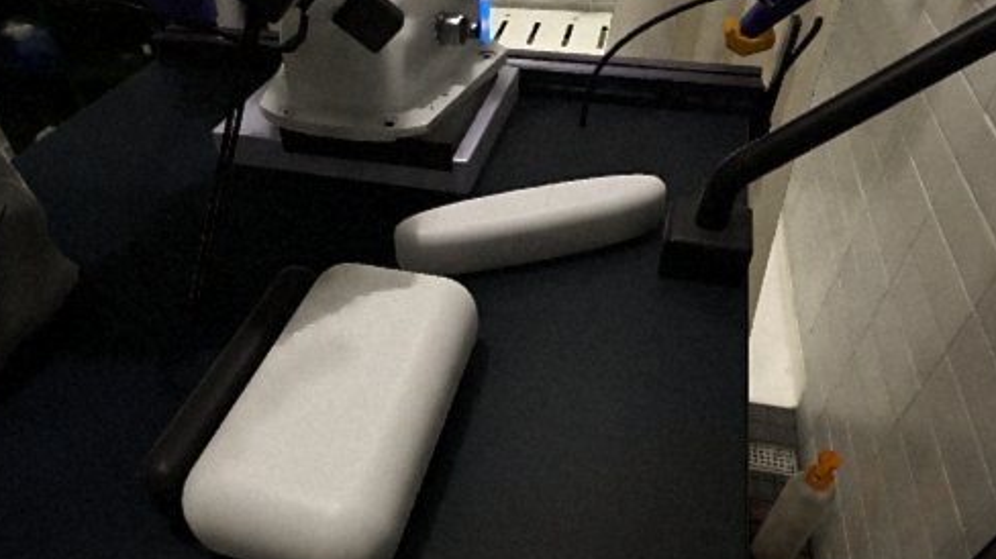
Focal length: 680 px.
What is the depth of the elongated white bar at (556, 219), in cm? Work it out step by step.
True size ≈ 17.6 cm
Edges: (396, 251), (664, 198)
Apparent size = √((664 − 396)² + (251 − 198)²) = 273 px
Distance = focal length × true size ÷ apparent size = 680 × 17.6 ÷ 273 = 43.8 cm
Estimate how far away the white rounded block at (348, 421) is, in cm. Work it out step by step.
True size ≈ 11.5 cm
Edges: (210, 369), (432, 453)
Apparent size = √((432 − 210)² + (453 − 369)²) = 237 px
Distance = focal length × true size ÷ apparent size = 680 × 11.5 ÷ 237 = 33.0 cm
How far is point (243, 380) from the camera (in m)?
0.33
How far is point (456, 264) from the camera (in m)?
0.43
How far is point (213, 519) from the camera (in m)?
0.27
